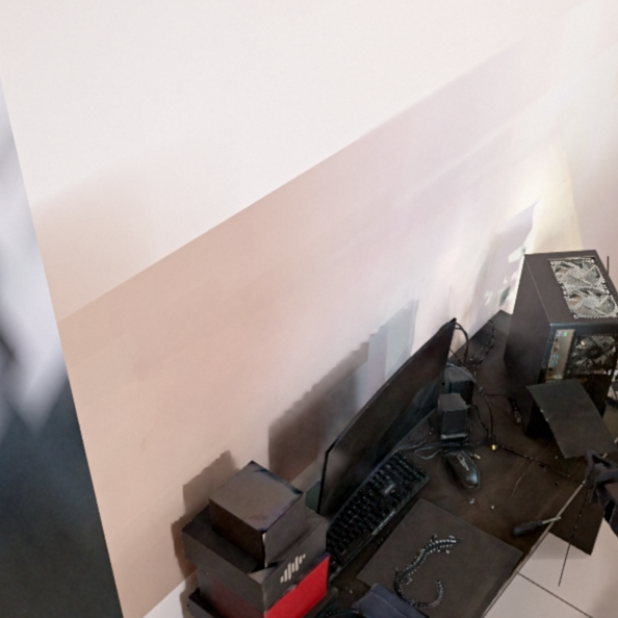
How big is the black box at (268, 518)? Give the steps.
Actual size: about 17.9 cm
Edges: (221, 485), (296, 538)
Size in pixels = sqrt((296 - 221)^2 + (538 - 485)^2) = 92 px
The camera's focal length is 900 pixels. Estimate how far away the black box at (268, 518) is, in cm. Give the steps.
Depth = focal length * actual size / size in pixels = 900 * 17.9 / 92 = 175.1 cm
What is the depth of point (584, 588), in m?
2.916
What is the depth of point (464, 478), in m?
2.256
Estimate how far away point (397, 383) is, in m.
2.015
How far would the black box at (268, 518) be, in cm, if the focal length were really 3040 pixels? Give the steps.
Depth = focal length * actual size / size in pixels = 3040 * 17.9 / 92 = 591.5 cm
